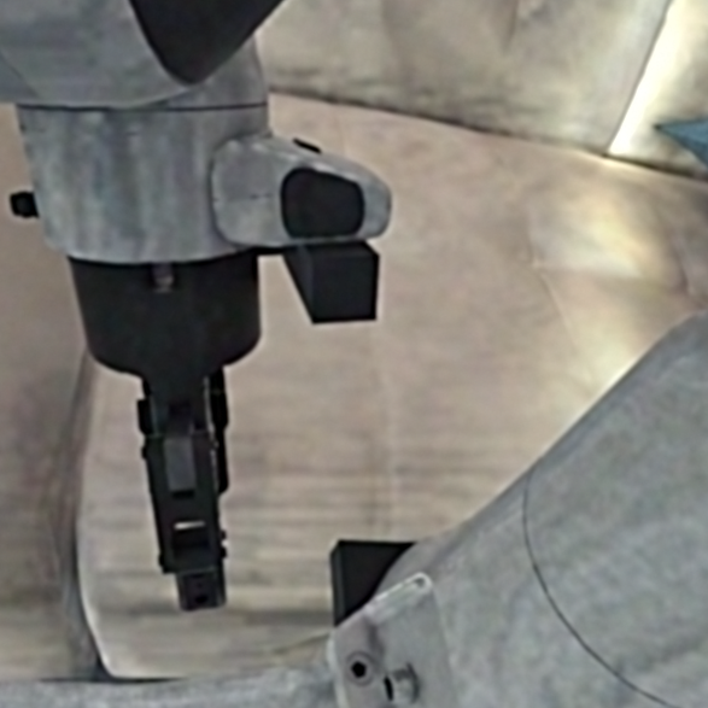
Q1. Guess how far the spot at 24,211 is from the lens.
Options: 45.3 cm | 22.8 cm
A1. 22.8 cm

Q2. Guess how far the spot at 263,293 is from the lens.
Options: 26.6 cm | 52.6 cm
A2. 52.6 cm

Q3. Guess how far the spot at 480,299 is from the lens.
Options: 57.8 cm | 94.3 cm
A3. 57.8 cm

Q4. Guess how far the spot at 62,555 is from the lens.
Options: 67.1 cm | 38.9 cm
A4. 38.9 cm

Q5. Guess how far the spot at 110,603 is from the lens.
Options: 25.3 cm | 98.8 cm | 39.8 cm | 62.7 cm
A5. 39.8 cm

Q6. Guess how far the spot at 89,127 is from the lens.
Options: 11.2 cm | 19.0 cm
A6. 19.0 cm

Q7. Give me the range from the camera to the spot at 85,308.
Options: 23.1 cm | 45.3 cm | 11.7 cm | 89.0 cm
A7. 23.1 cm

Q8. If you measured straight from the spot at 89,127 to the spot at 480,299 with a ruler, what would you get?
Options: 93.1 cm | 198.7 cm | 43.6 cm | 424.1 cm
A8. 43.6 cm

